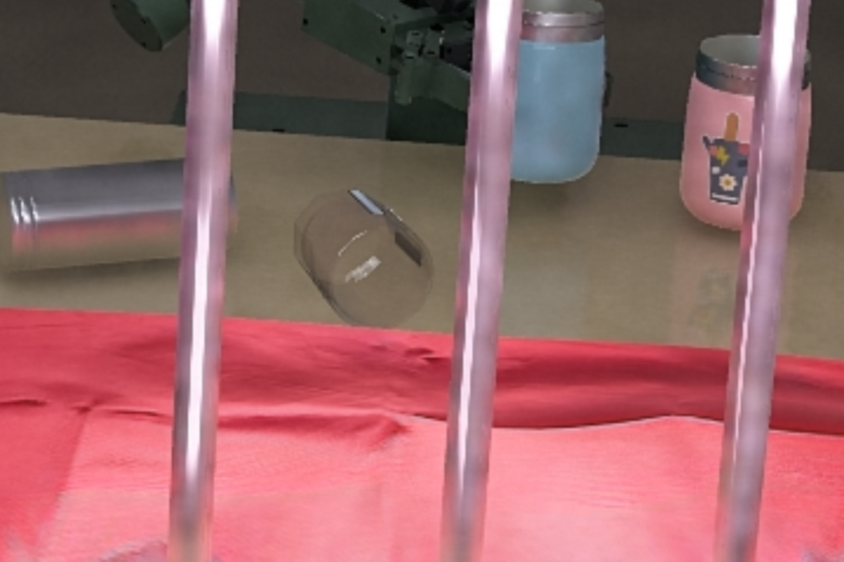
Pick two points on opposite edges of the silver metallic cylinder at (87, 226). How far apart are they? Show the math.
Real size ≈ 6.2 cm
Edge pixels: (83, 165), (90, 262)
Apparent size = √((90 − 83)² + (262 − 165)²) = 97 px
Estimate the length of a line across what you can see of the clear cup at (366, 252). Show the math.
Real size ≈ 6.9 cm
Edge pixels: (324, 296), (401, 218)
Apparent size = √((401 − 324)² + (296 − 218)²) = 110 px
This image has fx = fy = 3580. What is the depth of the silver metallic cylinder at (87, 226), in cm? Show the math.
Distance = focal length × real size / apparent size = 3580 × 6.2 / 97 = 228.8 cm
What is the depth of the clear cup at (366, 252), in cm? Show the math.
Distance = focal length × real size / apparent size = 3580 × 6.9 / 110 = 224.6 cm
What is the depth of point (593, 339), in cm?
222.4
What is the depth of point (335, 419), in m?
1.98
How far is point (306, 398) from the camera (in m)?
2.02
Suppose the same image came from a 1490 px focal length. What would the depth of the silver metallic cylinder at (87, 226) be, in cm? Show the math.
Distance = focal length × real size / apparent size = 1490 × 6.2 / 97 = 95.2 cm
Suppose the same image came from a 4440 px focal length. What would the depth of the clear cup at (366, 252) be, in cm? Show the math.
Distance = focal length × real size / apparent size = 4440 × 6.9 / 110 = 278.5 cm
